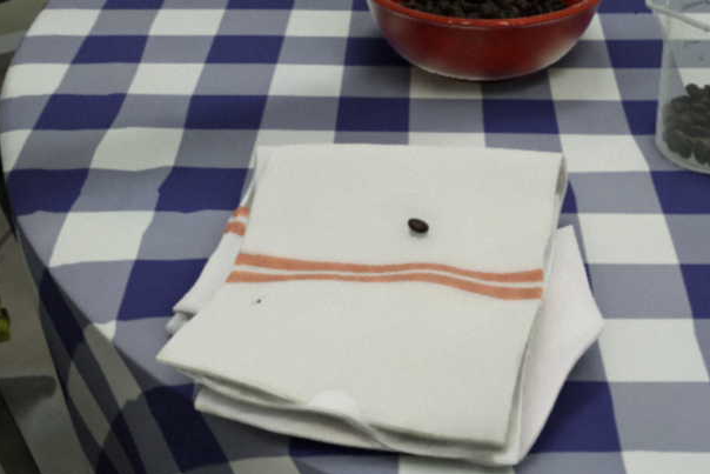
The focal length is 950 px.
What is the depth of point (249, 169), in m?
0.52
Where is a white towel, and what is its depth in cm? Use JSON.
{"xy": [464, 359], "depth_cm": 36.7}
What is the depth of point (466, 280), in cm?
39.9
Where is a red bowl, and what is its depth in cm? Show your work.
Location: (489, 53)
Opposite edges: (387, 41), (577, 41)
Span in pixels = 577 - 387 = 190 px
Real span ≈ 11.4 cm
Distance from the camera = focal length * real span / span in pixels = 950 * 11.4 / 190 = 57.0 cm
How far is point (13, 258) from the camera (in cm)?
165.7
